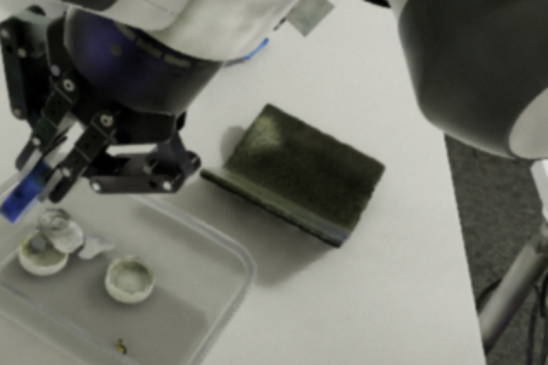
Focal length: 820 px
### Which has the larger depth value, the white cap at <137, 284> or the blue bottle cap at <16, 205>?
white cap

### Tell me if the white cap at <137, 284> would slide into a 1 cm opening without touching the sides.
nope

